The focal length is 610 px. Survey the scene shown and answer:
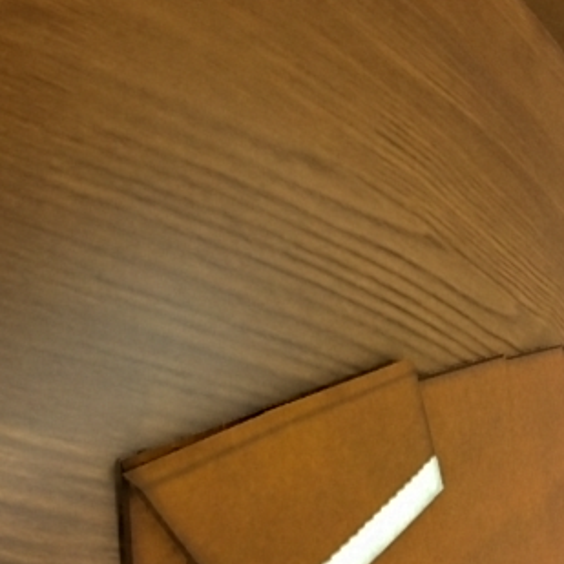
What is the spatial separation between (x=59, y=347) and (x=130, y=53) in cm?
9.6

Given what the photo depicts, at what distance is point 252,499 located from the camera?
17.2 centimetres

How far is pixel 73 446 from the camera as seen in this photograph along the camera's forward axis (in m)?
0.149

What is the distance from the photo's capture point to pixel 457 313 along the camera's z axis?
0.273m

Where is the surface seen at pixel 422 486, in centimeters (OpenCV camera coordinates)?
(5.7, 7.9, 22.6)

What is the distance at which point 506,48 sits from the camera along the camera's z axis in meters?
0.368

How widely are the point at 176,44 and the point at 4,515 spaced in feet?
0.508

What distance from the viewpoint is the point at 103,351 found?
15.9 centimetres

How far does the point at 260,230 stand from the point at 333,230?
3.5cm

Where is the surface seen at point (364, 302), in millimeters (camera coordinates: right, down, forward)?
(31, 7, 231)

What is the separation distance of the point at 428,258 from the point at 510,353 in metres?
0.082

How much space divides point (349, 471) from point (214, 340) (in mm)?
67

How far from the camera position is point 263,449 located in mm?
178

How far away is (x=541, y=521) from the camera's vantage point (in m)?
0.303

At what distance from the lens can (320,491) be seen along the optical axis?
19.0cm

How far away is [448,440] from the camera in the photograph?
0.248m

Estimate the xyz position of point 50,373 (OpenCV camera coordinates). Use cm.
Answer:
(-6.0, 2.3, 14.8)

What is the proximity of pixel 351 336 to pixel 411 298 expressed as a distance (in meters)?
0.042
